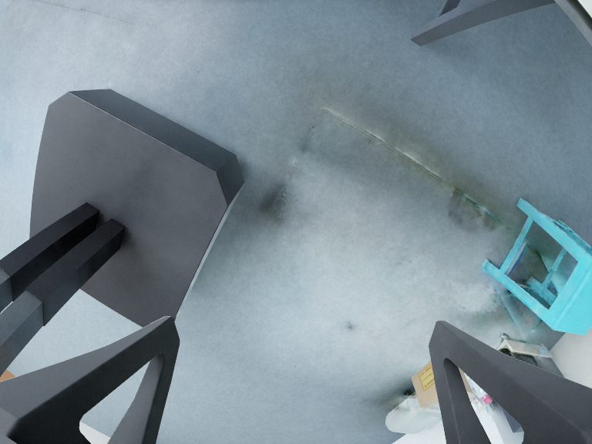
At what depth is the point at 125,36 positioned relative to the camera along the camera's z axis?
2.492ft

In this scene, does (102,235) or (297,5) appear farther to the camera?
(297,5)

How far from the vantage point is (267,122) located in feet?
2.869

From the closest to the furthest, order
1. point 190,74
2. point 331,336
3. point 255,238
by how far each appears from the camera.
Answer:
point 190,74 → point 255,238 → point 331,336

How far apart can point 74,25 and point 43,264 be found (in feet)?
2.781

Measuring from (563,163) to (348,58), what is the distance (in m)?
0.934

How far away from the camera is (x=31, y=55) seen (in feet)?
2.472

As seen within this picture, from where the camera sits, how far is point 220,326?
119.0 centimetres

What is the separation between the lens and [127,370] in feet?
0.239

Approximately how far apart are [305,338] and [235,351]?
0.321 m

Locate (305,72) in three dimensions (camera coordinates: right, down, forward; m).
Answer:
(0.028, -0.432, 0.812)

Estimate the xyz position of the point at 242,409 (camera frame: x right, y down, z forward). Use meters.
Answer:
(-0.293, 1.025, 1.441)

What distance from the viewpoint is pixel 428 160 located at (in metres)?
0.899

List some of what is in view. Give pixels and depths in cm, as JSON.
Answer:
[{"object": "turquoise stool", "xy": [572, 297], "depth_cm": 61.7}]

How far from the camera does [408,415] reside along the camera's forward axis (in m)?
1.268

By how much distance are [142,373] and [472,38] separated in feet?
6.782

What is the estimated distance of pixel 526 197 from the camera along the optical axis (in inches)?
36.54

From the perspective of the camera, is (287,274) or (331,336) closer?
(287,274)
